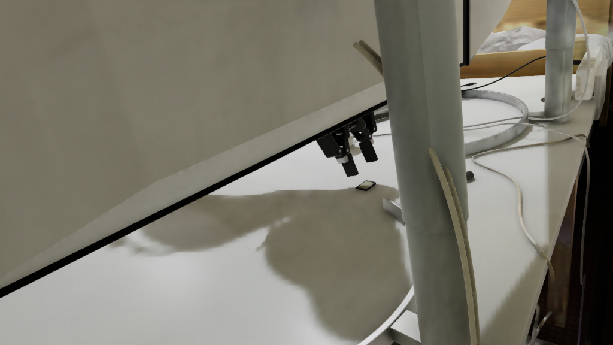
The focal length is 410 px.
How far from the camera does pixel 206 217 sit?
0.726 meters

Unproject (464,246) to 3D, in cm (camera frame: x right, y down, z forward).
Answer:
(10.3, 4.8, 27.1)

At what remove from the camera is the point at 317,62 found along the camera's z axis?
0.332 metres

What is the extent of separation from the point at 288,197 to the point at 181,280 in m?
0.244

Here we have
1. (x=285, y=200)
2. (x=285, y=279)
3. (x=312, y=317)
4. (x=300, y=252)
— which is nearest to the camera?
(x=312, y=317)

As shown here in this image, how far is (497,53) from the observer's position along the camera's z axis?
48.98 inches

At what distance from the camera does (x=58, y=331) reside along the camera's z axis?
512 mm

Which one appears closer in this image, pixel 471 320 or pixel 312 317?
pixel 471 320

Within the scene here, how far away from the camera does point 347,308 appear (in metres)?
0.453

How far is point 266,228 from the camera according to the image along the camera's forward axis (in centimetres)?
64.9

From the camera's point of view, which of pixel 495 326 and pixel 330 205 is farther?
pixel 330 205

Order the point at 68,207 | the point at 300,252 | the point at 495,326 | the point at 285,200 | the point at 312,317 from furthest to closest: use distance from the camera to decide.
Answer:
the point at 285,200, the point at 300,252, the point at 312,317, the point at 495,326, the point at 68,207

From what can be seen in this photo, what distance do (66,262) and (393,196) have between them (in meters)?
0.499

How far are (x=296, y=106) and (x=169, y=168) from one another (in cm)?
11.3

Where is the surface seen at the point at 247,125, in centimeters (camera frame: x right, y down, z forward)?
(-4.2, -3.4, 29.6)

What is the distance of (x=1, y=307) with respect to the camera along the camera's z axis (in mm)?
586

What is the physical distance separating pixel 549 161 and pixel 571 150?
0.058 metres

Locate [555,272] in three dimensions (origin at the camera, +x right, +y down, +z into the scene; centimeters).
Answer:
(84.6, 33.8, 140.7)

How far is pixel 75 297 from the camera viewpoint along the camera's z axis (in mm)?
574

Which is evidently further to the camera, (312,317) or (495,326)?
(312,317)

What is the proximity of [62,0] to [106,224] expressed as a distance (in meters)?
0.130

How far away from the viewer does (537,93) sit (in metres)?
1.000

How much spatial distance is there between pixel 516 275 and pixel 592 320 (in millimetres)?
1225
